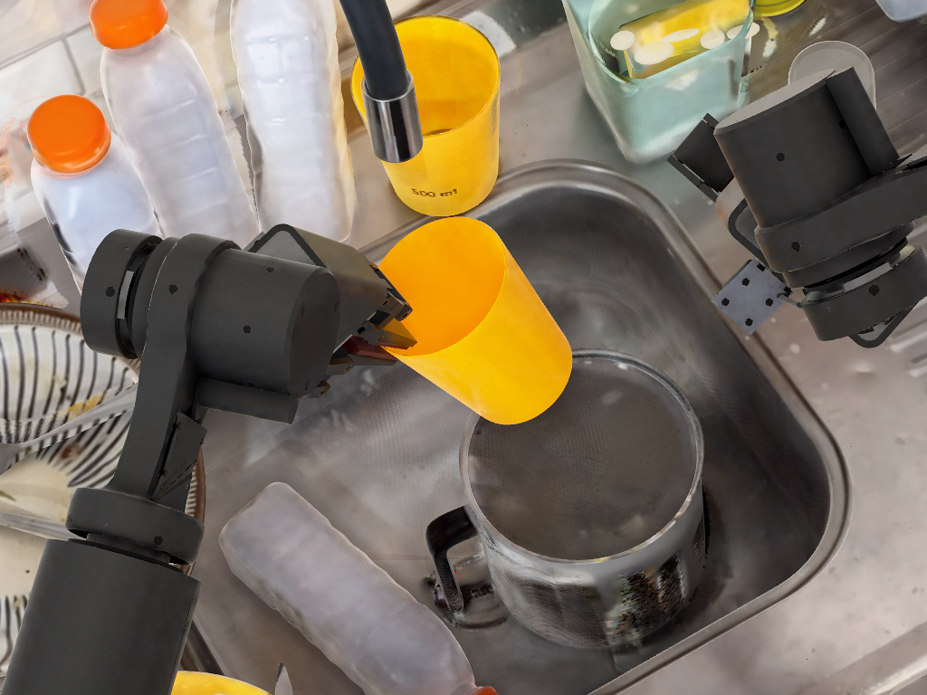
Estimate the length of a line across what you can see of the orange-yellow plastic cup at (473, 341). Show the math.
Actual size ~ 12.9 cm
Endpoints: (404, 238), (526, 420)
Size in pixels = sqrt((526 - 404)**2 + (420 - 238)**2) = 219 px
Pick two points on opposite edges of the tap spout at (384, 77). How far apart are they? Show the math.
Actual size ~ 2.5 cm
Endpoints: (360, 83), (409, 72)
Size in pixels = sqrt((409 - 360)**2 + (83 - 72)**2) = 50 px
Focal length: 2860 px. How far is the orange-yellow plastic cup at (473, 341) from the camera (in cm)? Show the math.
Distance from the camera = focal length * actual size / size in pixels = 2860 * 12.9 / 219 = 168.5 cm
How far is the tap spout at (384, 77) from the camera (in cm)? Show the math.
Distance from the camera = focal length * actual size / size in pixels = 2860 * 2.5 / 50 = 143.0 cm
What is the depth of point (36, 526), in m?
1.679
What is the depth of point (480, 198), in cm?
181.4
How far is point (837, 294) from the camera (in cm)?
120.6
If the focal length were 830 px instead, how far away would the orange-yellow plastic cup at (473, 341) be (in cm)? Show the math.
Distance from the camera = focal length * actual size / size in pixels = 830 * 12.9 / 219 = 48.9 cm
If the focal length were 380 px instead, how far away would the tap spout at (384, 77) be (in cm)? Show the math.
Distance from the camera = focal length * actual size / size in pixels = 380 * 2.5 / 50 = 19.0 cm
